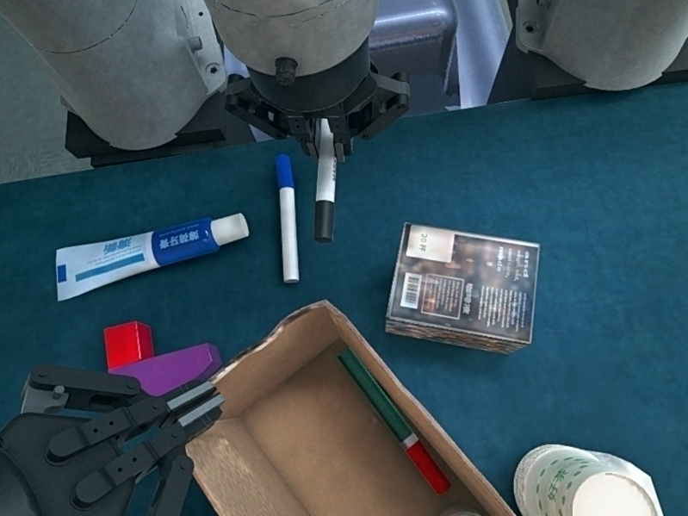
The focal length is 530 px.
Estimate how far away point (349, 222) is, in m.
0.54
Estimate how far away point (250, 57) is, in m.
0.26
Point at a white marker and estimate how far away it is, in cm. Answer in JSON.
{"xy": [289, 234], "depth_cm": 52.5}
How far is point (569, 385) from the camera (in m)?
0.47
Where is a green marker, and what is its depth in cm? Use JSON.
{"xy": [395, 427], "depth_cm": 45.9}
